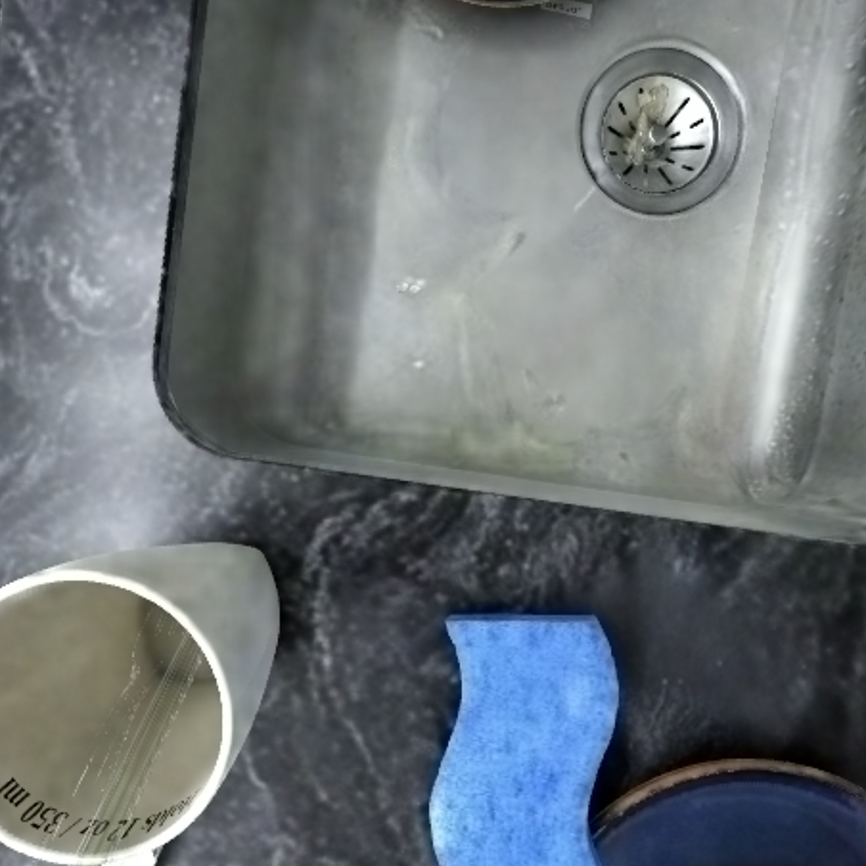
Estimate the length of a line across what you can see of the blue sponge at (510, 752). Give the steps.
Actual span ≈ 6.8 cm
Endpoints: (446, 749), (603, 757)
Apparent span = √((603 − 446)² + (757 − 749)²) = 157 px
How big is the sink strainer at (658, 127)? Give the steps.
Actual span ≈ 8.3 cm
Endpoints: (658, 76), (658, 193)
Apparent span = 193 − 76 = 117 px
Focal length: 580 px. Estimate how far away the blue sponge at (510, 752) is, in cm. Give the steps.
Distance = focal length × actual span / apparent span = 580 × 6.8 / 157 = 25.1 cm
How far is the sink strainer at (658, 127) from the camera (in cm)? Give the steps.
Distance = focal length × actual span / apparent span = 580 × 8.3 / 117 = 41.1 cm
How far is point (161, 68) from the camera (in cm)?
26.7
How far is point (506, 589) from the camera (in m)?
0.287
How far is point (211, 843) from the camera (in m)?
0.293
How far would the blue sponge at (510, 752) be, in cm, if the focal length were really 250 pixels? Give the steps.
Distance = focal length × actual span / apparent span = 250 × 6.8 / 157 = 10.8 cm
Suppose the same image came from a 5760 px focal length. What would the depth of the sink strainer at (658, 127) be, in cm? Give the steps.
Distance = focal length × actual span / apparent span = 5760 × 8.3 / 117 = 408.6 cm
